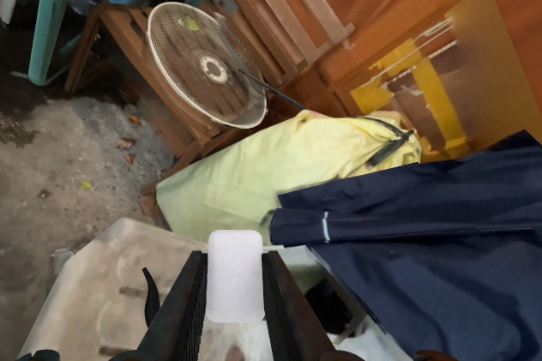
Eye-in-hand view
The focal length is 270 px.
How much should the hand move in the plane normal to the approach direction to point right at the wavy black strip (cm)? Reply in plain English.
Answer:
10.4 cm left and 13.1 cm down to line up with the wavy black strip.
How far does the TCP still need to travel forward to reach the level of the wavy black strip (cm)? Tell me briefly.
Answer:
Approx. 20.9 cm.
